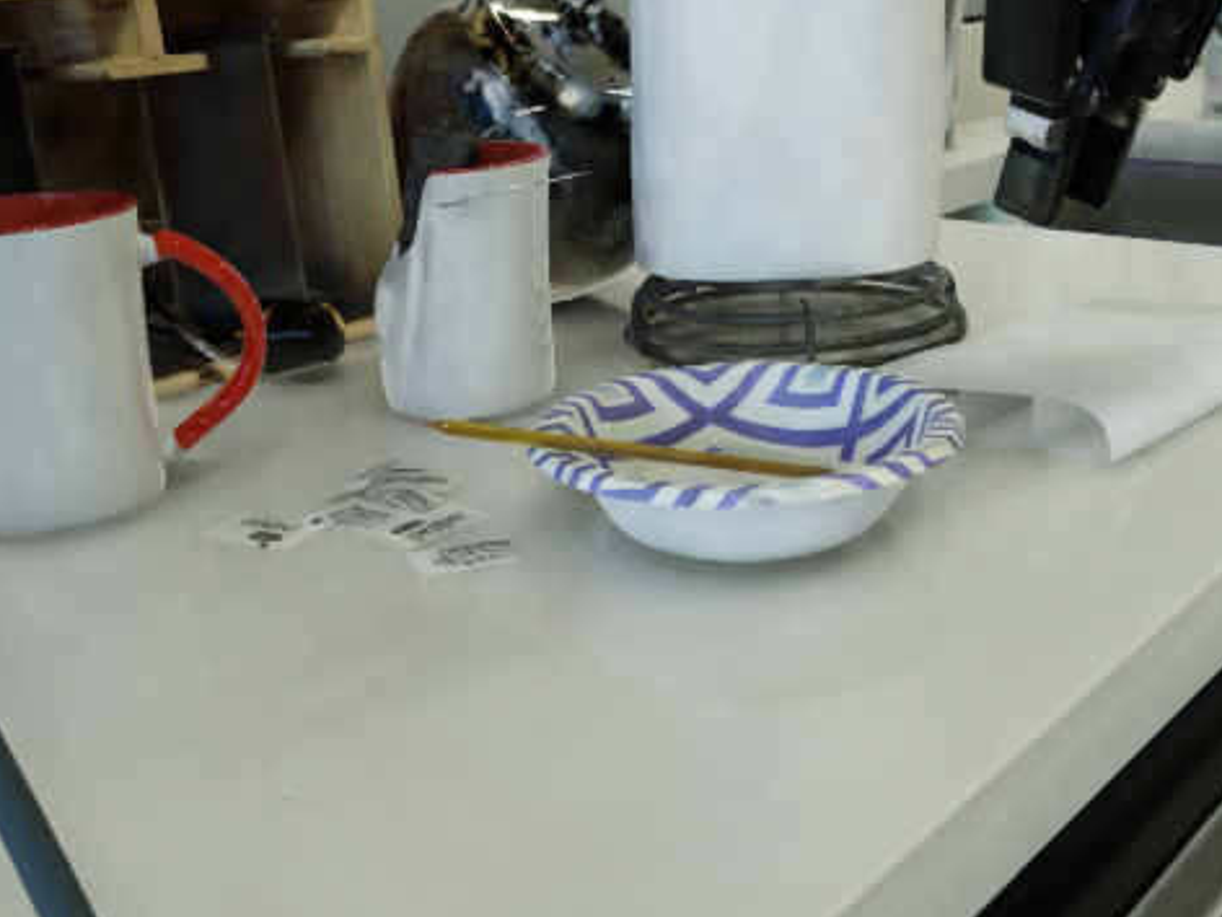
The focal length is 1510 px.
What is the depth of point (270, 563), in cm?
51.6
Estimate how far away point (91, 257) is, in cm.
52.5
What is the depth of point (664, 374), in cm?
58.2
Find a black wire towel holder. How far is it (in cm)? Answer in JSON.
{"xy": [935, 288], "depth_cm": 72.0}
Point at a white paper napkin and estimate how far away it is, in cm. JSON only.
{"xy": [1042, 392], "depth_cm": 58.7}
